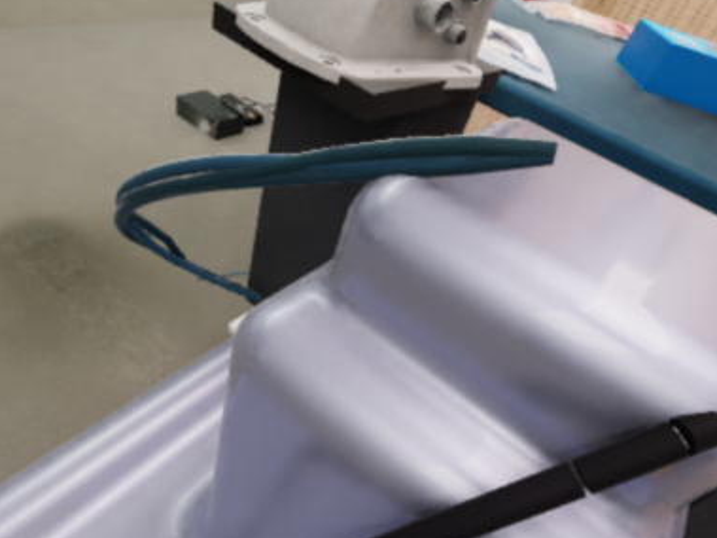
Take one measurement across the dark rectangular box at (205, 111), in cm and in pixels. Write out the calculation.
True size ≈ 25.0 cm
Endpoints: (180, 94), (239, 134)
Apparent size = sqrt((239 - 180)^2 + (134 - 94)^2) = 71 px
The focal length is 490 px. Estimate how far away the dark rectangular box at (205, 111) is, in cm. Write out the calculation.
Depth = focal length * true size / apparent size = 490 * 25.0 / 71 = 172.5 cm
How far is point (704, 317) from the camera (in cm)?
20.7
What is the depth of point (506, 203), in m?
0.236
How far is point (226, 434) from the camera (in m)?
0.317
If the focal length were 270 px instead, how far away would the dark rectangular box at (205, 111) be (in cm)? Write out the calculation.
Depth = focal length * true size / apparent size = 270 * 25.0 / 71 = 95.1 cm
